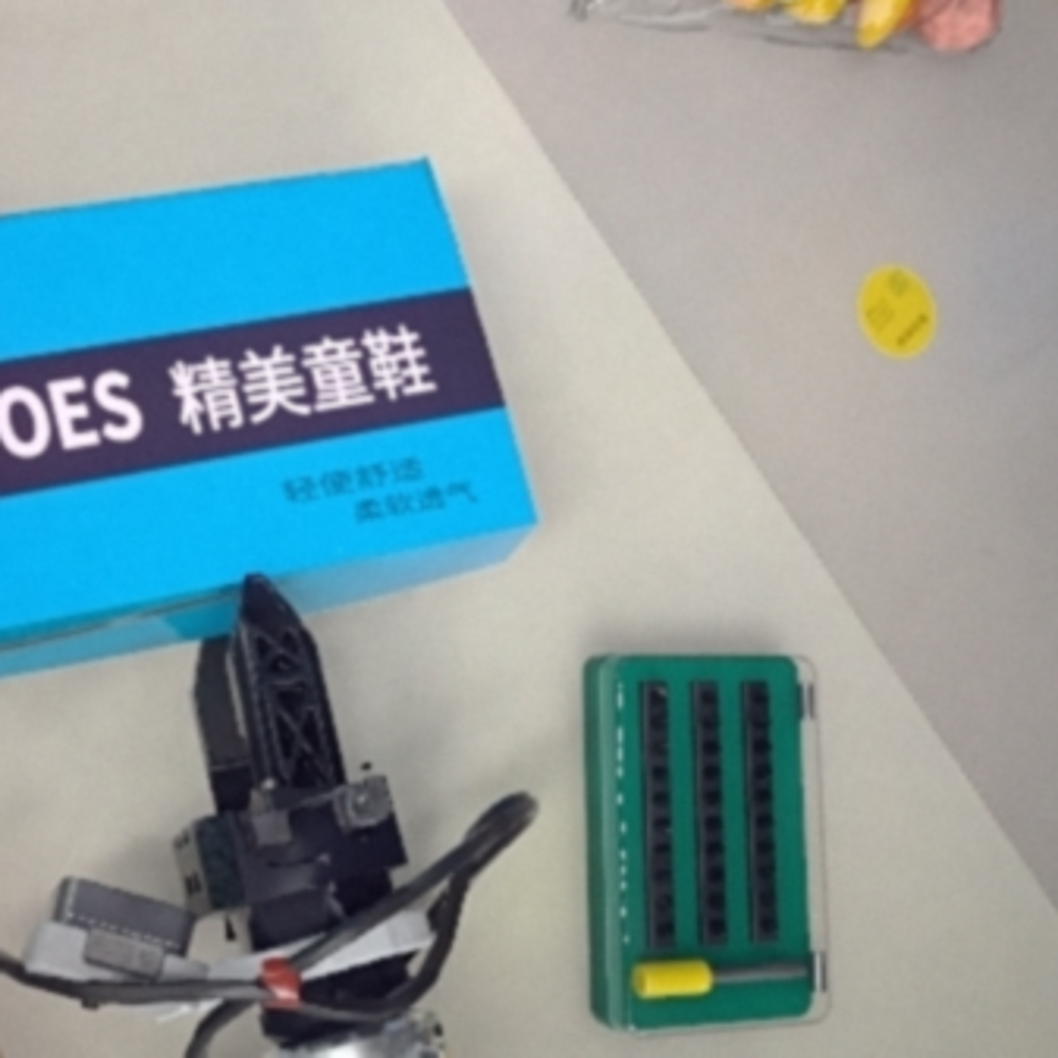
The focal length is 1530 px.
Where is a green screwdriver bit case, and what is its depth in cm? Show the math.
Pixel: (676, 839)
Edge pixels: (702, 653), (711, 1032)
Span in the image = √((711 − 702)² + (1032 − 653)²) = 379 px
True span ≈ 15.1 cm
Depth = focal length × true span ÷ span in the image = 1530 × 15.1 ÷ 379 = 61.0 cm
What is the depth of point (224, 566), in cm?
50.0
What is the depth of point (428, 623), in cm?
63.0
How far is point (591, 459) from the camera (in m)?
0.665
